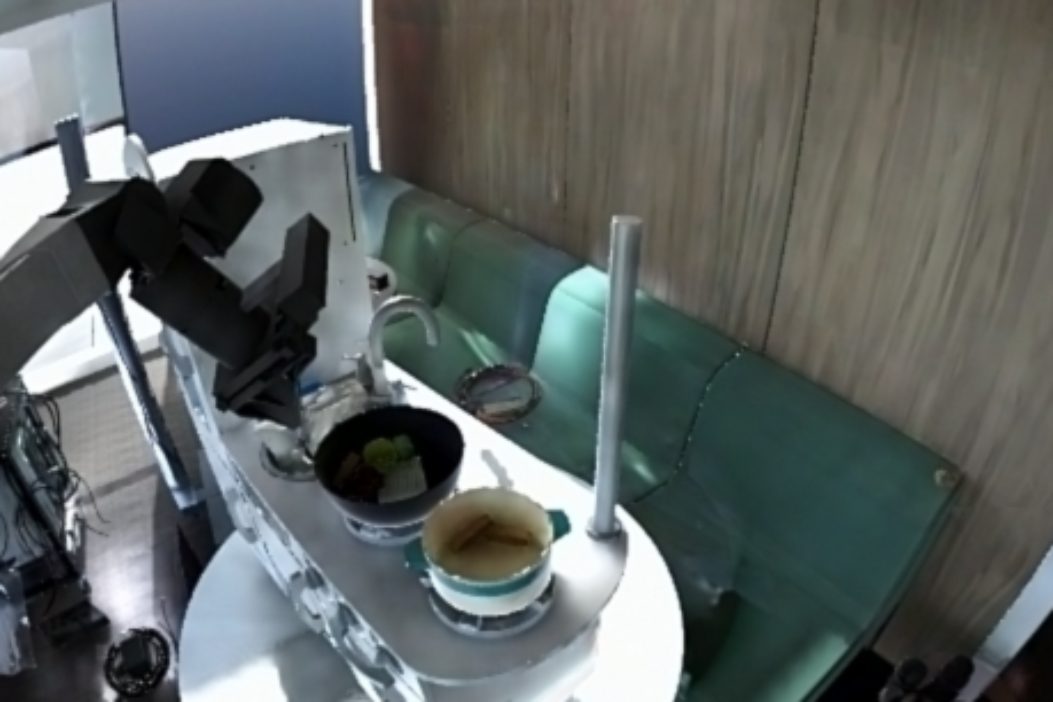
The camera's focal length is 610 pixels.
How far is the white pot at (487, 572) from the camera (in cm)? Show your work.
Physical size: about 13.2 cm
Edge pixels: (425, 520), (550, 577)
Size in pixels = sqrt((550 - 425)^2 + (577 - 520)^2) = 137 px
Distance = focal length * physical size / size in pixels = 610 * 13.2 / 137 = 58.8 cm
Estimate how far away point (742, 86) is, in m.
1.518
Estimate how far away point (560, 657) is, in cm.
79.1
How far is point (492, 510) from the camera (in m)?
0.620
